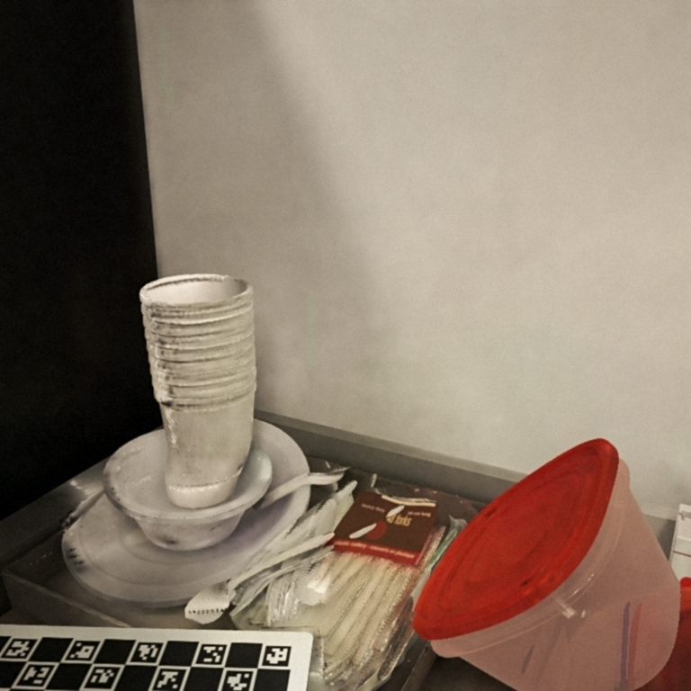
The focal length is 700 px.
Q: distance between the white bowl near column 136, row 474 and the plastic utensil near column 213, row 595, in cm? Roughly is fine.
about 17 cm

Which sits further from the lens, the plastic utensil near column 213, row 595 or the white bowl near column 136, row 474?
the white bowl

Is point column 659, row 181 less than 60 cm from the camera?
yes

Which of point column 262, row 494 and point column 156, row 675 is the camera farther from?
point column 262, row 494

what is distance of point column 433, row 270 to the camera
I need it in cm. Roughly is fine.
about 59 cm

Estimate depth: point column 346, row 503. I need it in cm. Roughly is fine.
about 58 cm

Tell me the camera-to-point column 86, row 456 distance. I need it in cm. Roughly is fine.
about 67 cm

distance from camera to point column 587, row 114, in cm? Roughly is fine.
about 50 cm

